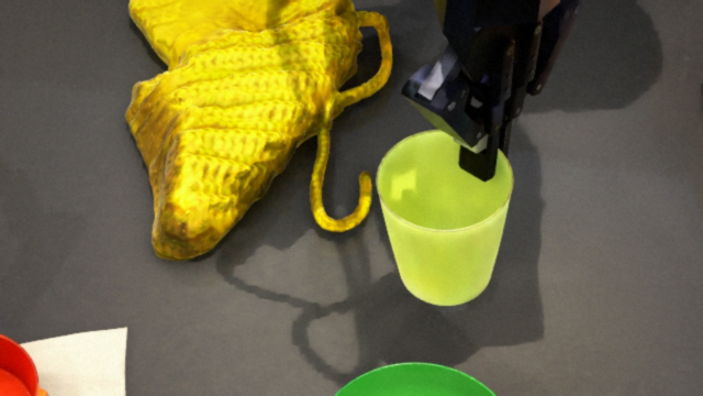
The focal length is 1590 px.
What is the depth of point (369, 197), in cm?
106.2
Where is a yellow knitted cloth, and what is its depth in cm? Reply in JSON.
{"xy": [250, 91], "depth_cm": 108.8}
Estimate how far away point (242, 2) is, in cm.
117.2
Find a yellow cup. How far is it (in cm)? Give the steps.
Position in the image: (431, 246)
Endpoints: (381, 204), (502, 232)
Span in pixels = sqrt((502 - 381)^2 + (232 - 204)^2) = 124 px
True span ≈ 7.3 cm
Depth = focal length * true span / span in pixels = 1590 * 7.3 / 124 = 93.6 cm
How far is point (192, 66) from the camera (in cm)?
110.2
